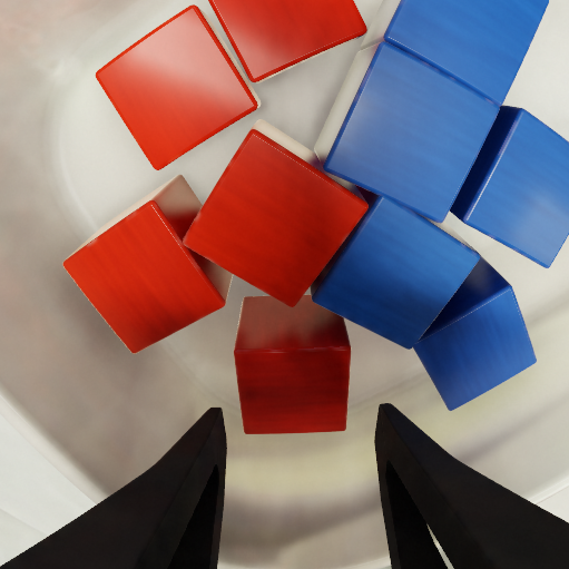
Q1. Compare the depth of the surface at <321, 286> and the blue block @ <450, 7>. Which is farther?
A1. the surface at <321, 286>

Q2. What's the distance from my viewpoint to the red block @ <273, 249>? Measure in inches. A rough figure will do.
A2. 4 inches

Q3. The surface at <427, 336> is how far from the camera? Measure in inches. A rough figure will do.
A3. 4 inches

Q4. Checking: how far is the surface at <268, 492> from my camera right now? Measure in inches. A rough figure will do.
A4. 5 inches

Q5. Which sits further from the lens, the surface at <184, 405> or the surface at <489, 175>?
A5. the surface at <184, 405>

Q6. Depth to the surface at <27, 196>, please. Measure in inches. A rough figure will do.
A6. 4 inches

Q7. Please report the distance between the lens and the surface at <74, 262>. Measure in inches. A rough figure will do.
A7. 4 inches

